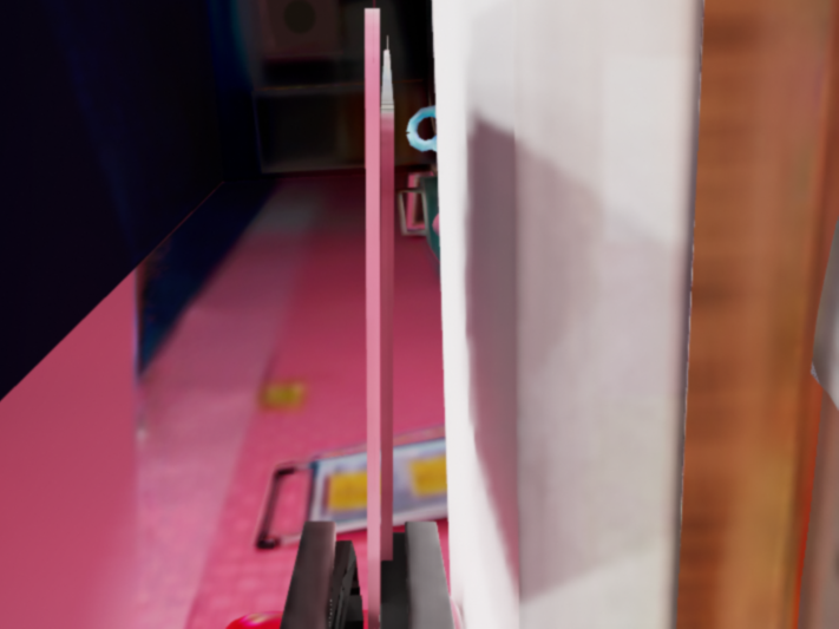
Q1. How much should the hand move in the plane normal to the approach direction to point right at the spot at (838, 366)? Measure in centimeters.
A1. You'd move 10.5 cm right and 1.1 cm down.

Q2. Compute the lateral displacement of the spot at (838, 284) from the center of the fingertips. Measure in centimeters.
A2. Should be 10.5 cm right.

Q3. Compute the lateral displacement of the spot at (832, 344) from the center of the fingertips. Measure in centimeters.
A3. Should be 10.5 cm right.

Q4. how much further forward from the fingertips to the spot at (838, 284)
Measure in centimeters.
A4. 9.6 cm more.

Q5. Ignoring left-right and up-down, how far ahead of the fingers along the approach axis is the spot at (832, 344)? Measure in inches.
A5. About 3.7 in, forward only.

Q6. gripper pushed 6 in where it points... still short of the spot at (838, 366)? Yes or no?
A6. No.

